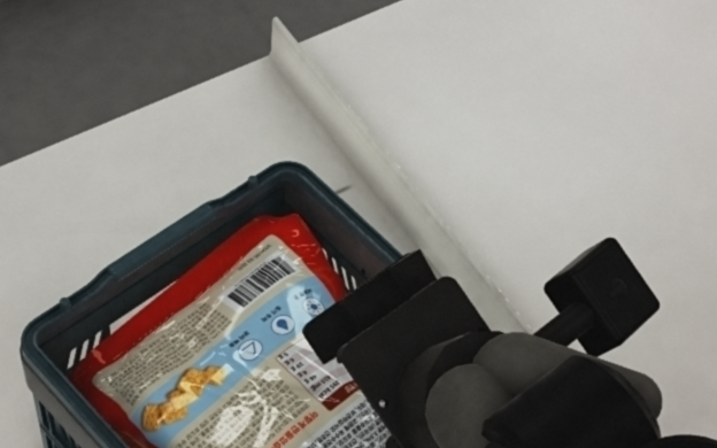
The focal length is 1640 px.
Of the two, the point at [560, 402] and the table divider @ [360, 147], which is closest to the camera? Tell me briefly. The point at [560, 402] is closer to the camera.
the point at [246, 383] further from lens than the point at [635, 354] No
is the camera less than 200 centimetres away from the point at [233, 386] Yes
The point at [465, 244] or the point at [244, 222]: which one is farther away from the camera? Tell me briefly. The point at [465, 244] is more distant.
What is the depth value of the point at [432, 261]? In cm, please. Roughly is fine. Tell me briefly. Somewhere near 115 centimetres.
